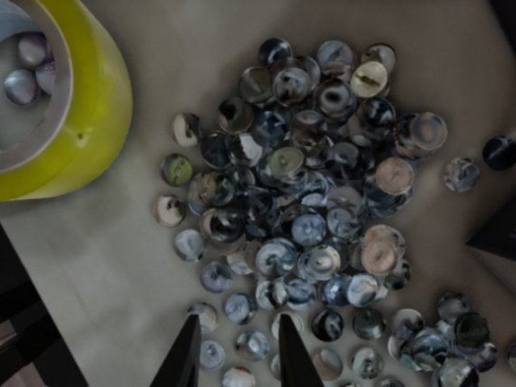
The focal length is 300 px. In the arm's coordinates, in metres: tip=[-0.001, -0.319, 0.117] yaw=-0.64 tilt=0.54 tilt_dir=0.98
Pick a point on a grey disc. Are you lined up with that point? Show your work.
Grey disc: at (339, 93)
Spot straight below the gripper: (245, 267)
Offset right in the image ≈ 0.053 m
Offset up in the image ≈ 0.099 m
Image right, in the arm's axes = (cos(yaw), sin(yaw)) = (cos(-0.64), sin(-0.64)) = (0.802, -0.597)
Image up, in the arm's axes = (-sin(yaw), cos(yaw)) = (0.597, 0.802)
Move = offset right × image right + offset up × image up = 0.053 × (0.802, -0.597) + 0.099 × (0.597, 0.802) = (0.102, 0.048) m
Target = tip + move = (-0.001, -0.319) + (0.102, 0.048) = (0.101, -0.271) m
Distance to move = √(0.102² + 0.048²) = 0.113 m
Lined up (within 0.02 m)? 0.113 ≥ 0.02, so no
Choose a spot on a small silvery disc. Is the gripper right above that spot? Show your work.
Small silvery disc: at (26, 87)
Spot straight below the gripper: (245, 267)
Offset right in the image ≈ -0.129 m
Offset up in the image ≈ 0.107 m
Image right, in the arm's axes = (cos(yaw), sin(yaw)) = (cos(-0.64), sin(-0.64)) = (0.802, -0.597)
Image up, in the arm's axes = (-sin(yaw), cos(yaw)) = (0.597, 0.802)
Move = offset right × image right + offset up × image up = -0.129 × (0.802, -0.597) + 0.107 × (0.597, 0.802) = (-0.040, 0.163) m
Target = tip + move = (-0.001, -0.319) + (-0.040, 0.163) = (-0.041, -0.156) m
Distance to move = √((-0.040)² + 0.163²) = 0.168 m
Lined up (within 0.02 m)? 0.168 ≥ 0.02, so no
